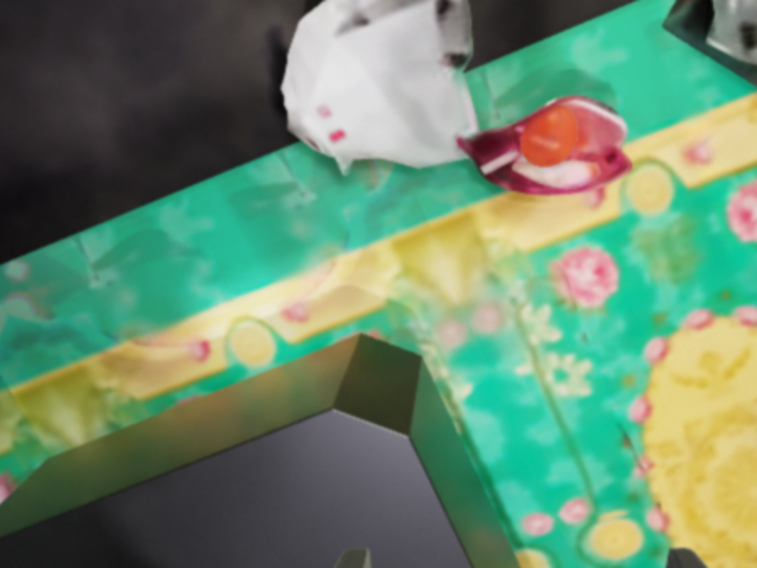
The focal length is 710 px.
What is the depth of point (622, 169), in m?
0.890
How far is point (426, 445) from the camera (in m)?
0.807
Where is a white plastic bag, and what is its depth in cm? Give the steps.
Location: (392, 87)
Edge pixels: (282, 84), (472, 52)
Apparent size = √((472 - 282)² + (84 - 52)²) = 193 px
True size ≈ 22.1 cm
Depth = focal length × true size / apparent size = 710 × 22.1 / 193 = 81.3 cm
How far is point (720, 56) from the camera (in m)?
0.905
